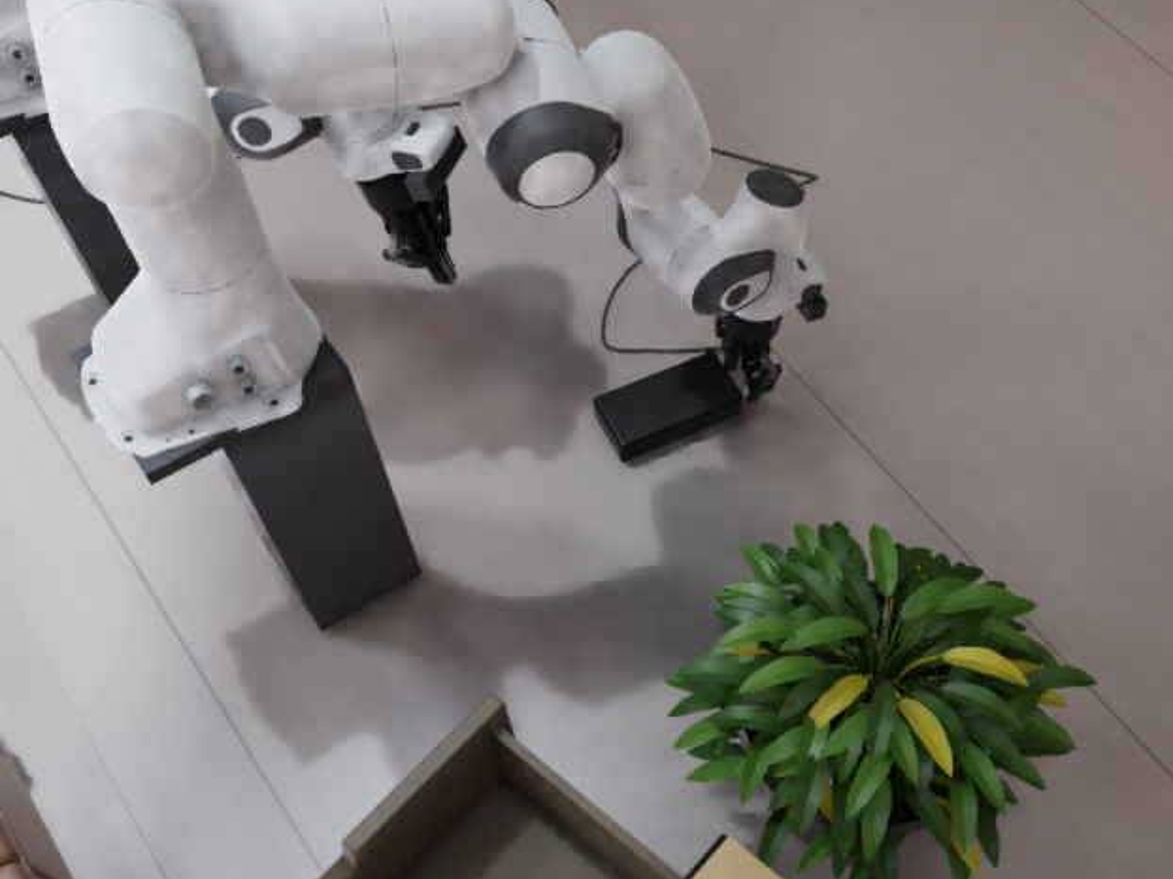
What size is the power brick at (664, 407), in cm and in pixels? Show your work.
Actual size ≈ 18.3 cm
Edge pixels: (604, 431), (733, 380)
Apparent size = √((733 − 604)² + (431 − 380)²) = 139 px
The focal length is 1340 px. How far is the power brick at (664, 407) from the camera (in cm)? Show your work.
Depth = focal length × actual size ÷ apparent size = 1340 × 18.3 ÷ 139 = 176.4 cm
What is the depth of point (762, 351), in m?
1.679
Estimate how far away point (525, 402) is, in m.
1.786
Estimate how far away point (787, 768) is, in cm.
127.1
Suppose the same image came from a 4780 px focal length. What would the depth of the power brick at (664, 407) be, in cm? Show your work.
Depth = focal length × actual size ÷ apparent size = 4780 × 18.3 ÷ 139 = 629.3 cm
